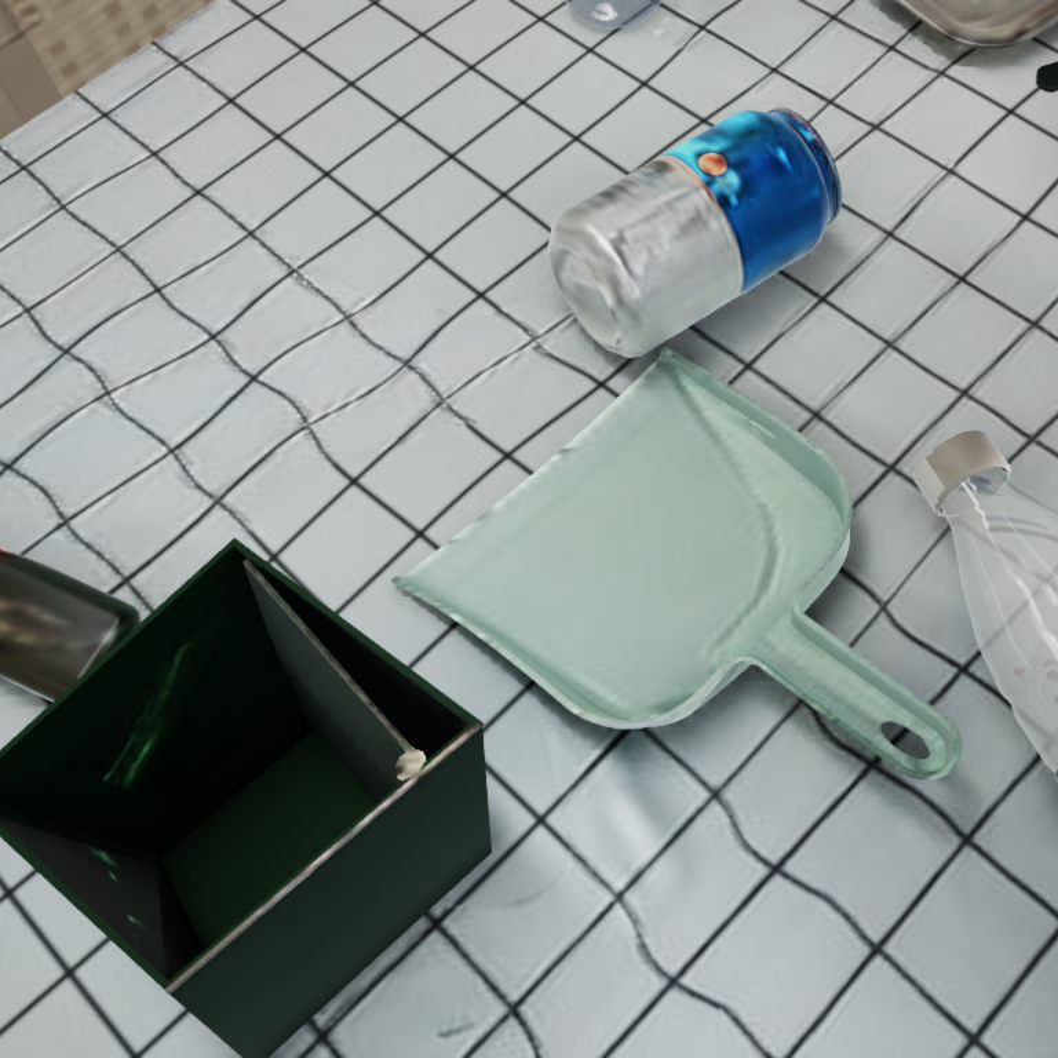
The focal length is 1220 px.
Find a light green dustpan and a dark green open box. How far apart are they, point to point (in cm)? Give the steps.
Light green dustpan: pixel (736, 511), depth ≈ 47.9 cm
Dark green open box: pixel (157, 794), depth ≈ 40.3 cm
Gap across the image ≈ 21.9 cm
Depth gap = 47.9 − 40.3 = 7.6 cm
Distance = √(gap across the image² + depth gap²) = √(21.9² + 7.6²) = 23.2 cm
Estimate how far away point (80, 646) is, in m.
0.437
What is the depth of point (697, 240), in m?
0.478
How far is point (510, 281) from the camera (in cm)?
54.7
